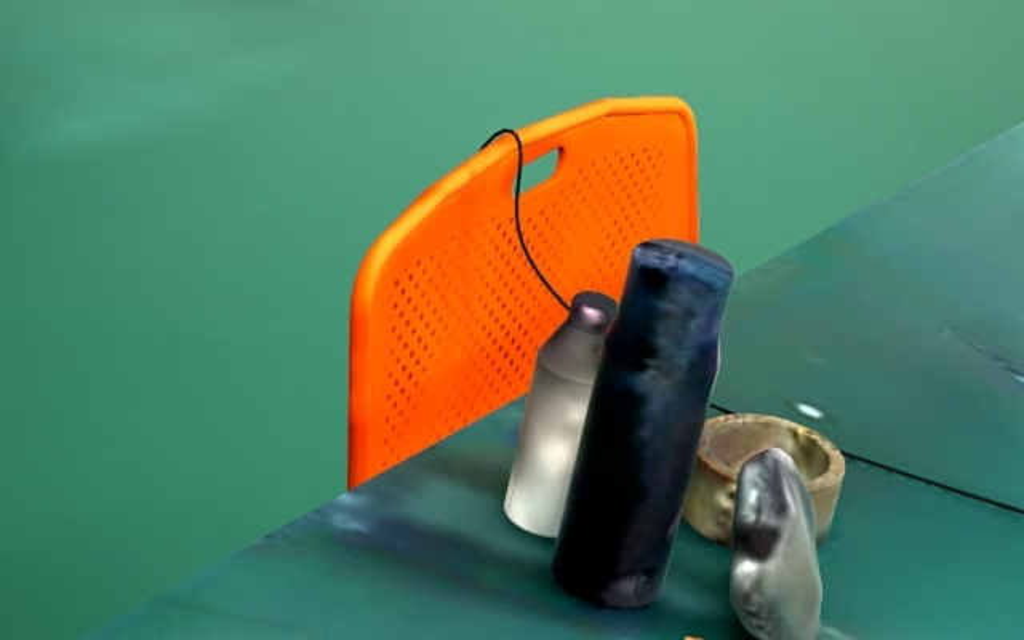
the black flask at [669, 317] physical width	0.06 metres
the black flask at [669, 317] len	0.21 metres
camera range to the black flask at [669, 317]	1.64 metres
